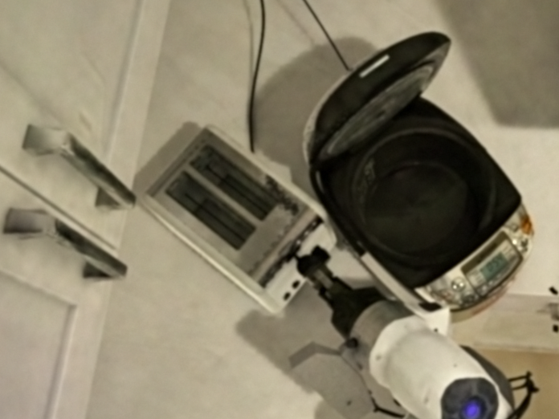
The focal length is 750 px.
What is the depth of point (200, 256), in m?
1.24
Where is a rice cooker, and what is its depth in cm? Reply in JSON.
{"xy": [361, 124], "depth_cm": 99.6}
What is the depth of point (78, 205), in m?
0.61
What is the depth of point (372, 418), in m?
1.13
